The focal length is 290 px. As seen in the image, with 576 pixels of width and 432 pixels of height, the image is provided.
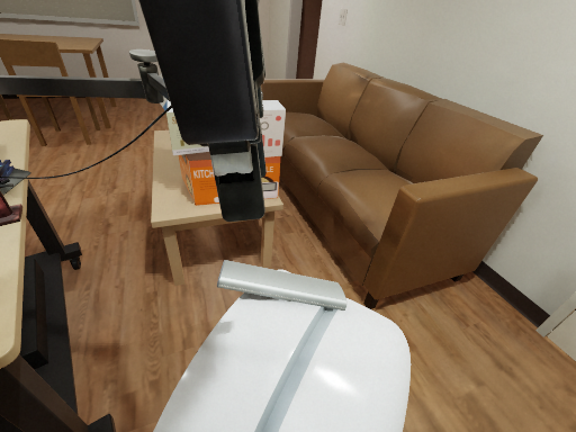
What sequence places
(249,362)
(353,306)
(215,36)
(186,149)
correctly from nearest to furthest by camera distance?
(215,36) < (249,362) < (353,306) < (186,149)

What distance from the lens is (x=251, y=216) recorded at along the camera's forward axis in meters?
0.144

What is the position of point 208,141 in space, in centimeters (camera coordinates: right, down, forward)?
(-2.8, -2.7, 10.2)

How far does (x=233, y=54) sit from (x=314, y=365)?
0.156 metres

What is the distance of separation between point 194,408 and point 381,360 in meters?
0.109

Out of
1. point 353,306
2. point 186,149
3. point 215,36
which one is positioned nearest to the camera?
point 215,36

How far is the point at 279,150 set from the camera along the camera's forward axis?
1253 millimetres

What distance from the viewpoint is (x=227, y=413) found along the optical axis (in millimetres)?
149

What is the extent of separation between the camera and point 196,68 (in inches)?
3.41

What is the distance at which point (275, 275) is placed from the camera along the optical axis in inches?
8.26

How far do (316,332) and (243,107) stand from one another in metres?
0.144

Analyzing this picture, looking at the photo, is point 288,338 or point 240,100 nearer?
point 240,100

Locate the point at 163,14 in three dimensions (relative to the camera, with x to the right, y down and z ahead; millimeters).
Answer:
(-34, -55, 78)

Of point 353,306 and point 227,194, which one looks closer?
point 227,194

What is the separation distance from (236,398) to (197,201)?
1.208m

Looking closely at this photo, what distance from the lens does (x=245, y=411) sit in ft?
0.487

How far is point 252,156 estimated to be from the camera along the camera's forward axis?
0.131m

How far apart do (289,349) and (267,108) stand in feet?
3.623

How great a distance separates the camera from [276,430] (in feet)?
0.470

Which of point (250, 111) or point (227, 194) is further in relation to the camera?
point (227, 194)

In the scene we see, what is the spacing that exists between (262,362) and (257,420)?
0.087 ft

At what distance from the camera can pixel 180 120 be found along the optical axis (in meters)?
0.096

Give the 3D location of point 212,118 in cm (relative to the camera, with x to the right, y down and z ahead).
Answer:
(-2.6, -3.3, 9.6)
